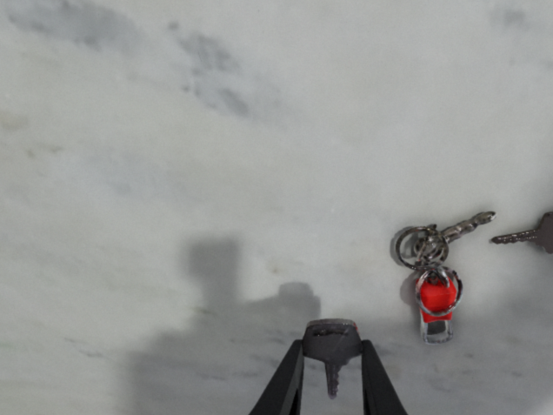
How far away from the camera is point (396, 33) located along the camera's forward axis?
94 millimetres

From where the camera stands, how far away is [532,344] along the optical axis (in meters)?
0.14

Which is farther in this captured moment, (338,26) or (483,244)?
(483,244)

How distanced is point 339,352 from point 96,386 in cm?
23.9

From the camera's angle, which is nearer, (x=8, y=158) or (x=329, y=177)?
(x=329, y=177)

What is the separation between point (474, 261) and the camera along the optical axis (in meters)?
0.13

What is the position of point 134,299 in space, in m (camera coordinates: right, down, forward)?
(-0.083, 0.059, 0.202)

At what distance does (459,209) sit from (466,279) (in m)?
0.05

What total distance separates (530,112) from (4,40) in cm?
23.4

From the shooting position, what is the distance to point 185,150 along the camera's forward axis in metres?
0.14

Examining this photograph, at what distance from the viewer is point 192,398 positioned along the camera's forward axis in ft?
0.80

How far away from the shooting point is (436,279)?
13.1 cm

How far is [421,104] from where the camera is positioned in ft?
0.34

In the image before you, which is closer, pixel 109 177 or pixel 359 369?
pixel 109 177

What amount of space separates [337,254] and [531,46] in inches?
5.33

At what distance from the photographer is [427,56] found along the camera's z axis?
94mm

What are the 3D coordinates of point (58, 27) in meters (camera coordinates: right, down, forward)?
(-0.085, -0.076, 0.133)

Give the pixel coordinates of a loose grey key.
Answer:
(344,342)
